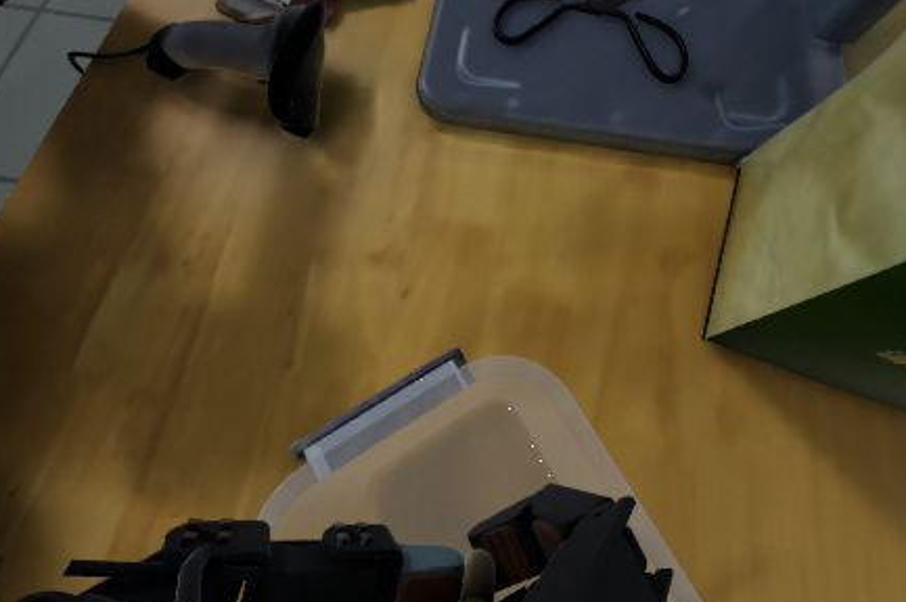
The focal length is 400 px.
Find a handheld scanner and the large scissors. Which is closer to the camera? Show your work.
Handheld scanner: at (260, 57), depth ≈ 33.3 cm
Large scissors: at (603, 7), depth ≈ 41.7 cm
Comparison: 33.3 < 41.7
Closer: handheld scanner
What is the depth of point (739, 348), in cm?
32.9
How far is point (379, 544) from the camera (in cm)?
12.1
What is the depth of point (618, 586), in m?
0.085
